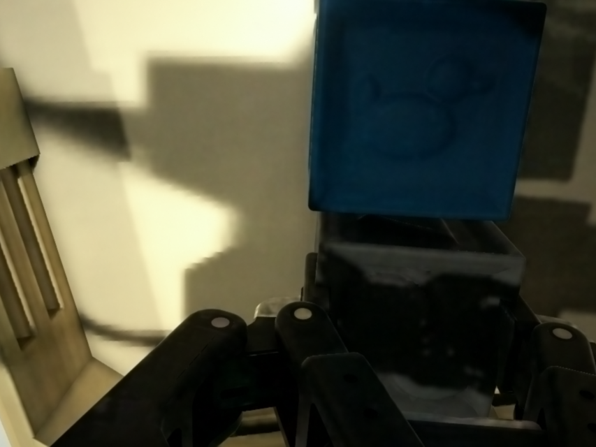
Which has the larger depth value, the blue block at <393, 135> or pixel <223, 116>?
Pixel <223, 116> is further away.

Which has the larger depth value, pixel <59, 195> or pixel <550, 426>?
Pixel <59, 195> is further away.

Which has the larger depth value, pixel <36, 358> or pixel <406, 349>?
Pixel <36, 358> is further away.

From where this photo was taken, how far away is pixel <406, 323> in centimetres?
14.3 centimetres, roughly.

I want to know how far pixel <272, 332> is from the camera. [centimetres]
12.3 centimetres.

